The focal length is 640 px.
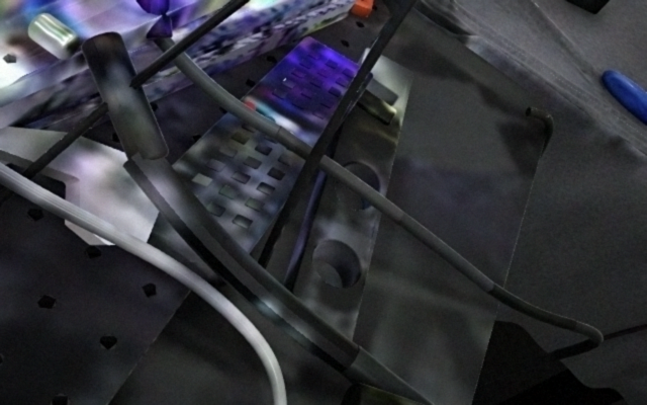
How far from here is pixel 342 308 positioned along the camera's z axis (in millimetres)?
269

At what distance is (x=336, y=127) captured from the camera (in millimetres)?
242

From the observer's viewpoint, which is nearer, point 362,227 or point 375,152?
point 362,227

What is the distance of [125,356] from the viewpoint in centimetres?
22.4

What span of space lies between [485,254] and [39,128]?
0.233m

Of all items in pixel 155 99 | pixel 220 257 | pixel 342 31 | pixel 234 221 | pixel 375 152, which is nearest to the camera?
pixel 220 257

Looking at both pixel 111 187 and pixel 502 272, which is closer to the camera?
pixel 111 187

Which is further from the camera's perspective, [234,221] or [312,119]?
[312,119]

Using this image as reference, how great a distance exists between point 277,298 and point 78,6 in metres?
0.128

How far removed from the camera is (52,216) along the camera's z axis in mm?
241

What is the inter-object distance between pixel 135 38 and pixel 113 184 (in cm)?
5.8

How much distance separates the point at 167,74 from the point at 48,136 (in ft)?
0.228

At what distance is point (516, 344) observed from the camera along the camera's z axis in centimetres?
132.2

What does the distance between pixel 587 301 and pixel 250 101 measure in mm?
466

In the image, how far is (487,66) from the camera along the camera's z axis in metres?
0.462

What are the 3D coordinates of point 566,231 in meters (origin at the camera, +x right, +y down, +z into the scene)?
(0.215, 0.025, 0.563)

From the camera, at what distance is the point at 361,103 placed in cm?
34.4

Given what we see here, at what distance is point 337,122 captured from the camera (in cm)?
24.1

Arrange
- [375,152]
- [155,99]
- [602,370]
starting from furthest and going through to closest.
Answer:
1. [602,370]
2. [375,152]
3. [155,99]

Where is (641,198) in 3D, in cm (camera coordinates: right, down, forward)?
(25.4, -0.3, 50.9)

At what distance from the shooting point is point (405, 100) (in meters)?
0.366

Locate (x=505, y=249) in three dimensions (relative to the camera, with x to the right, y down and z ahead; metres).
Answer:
(0.104, 0.027, 0.362)

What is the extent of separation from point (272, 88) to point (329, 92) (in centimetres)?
3.1
